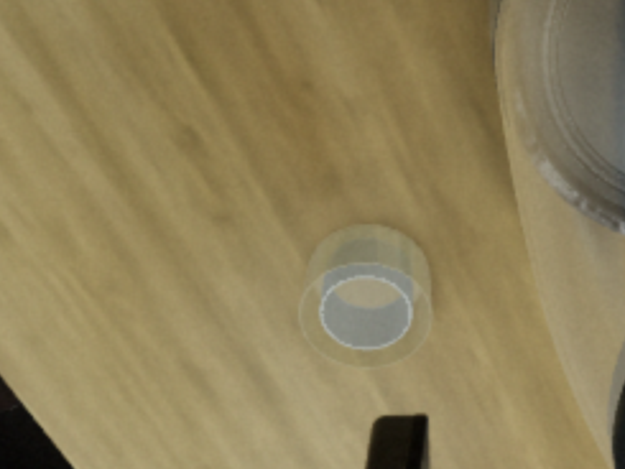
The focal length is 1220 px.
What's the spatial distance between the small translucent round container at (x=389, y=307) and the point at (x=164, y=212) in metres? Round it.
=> Roughly 0.09 metres in a straight line.
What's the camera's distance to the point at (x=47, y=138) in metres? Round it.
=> Estimated at 0.46 metres.
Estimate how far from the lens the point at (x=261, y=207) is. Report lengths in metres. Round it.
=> Its depth is about 0.47 metres.
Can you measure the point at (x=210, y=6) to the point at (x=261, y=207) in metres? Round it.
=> I'd say 0.08 metres.
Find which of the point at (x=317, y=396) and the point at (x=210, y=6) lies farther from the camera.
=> The point at (x=317, y=396) is farther.
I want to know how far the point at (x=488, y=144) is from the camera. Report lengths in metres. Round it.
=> About 0.45 metres from the camera.
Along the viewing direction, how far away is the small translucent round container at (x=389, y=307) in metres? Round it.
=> About 0.49 metres.
